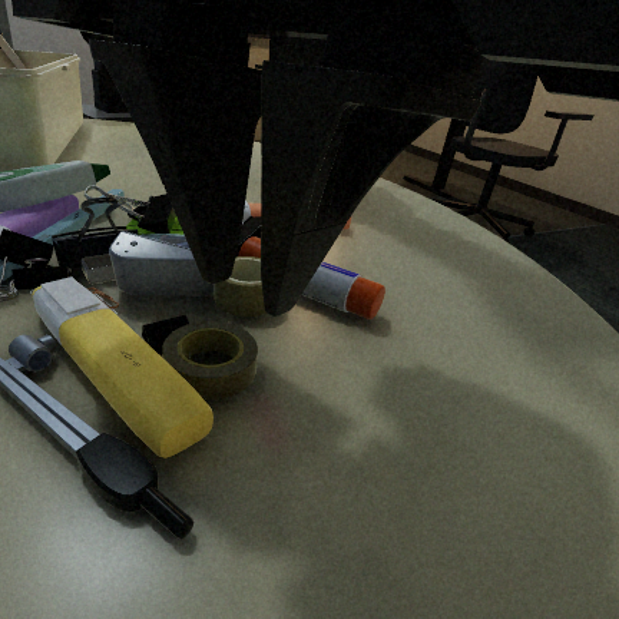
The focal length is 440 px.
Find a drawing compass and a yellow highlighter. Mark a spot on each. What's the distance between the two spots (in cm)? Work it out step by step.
Drawing compass: pixel (119, 483), depth ≈ 12.3 cm
Yellow highlighter: pixel (135, 391), depth ≈ 14.4 cm
Difference in the image plane ≈ 2.2 cm
Depth difference = 14.4 - 12.3 = 2.1 cm
Straight-line distance = √(difference in the image plane² + depth difference²) = √(2.2² + 2.1²) = 3.0 cm
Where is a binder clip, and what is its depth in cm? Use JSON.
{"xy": [23, 250], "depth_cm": 23.2}
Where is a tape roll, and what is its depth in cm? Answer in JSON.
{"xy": [222, 376], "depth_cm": 15.9}
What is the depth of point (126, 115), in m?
0.70
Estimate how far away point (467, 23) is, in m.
0.06
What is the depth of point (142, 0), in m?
0.12
